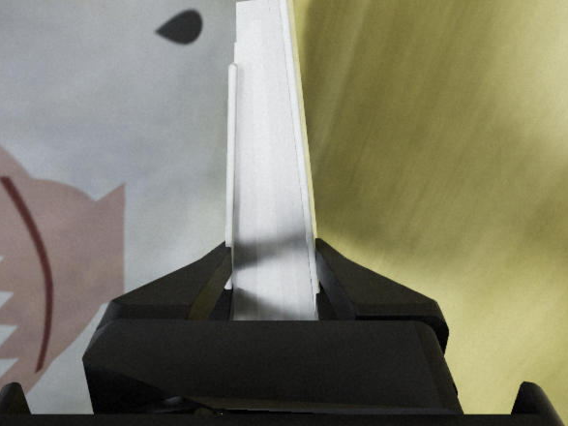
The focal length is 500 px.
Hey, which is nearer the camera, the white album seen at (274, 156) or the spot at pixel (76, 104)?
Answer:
white album seen at (274, 156)
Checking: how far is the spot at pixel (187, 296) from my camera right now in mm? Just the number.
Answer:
111
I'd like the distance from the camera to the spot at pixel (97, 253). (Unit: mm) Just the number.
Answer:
354
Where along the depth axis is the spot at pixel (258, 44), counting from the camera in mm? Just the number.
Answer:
142
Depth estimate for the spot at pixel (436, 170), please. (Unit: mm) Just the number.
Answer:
273
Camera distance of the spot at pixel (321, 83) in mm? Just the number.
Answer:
330
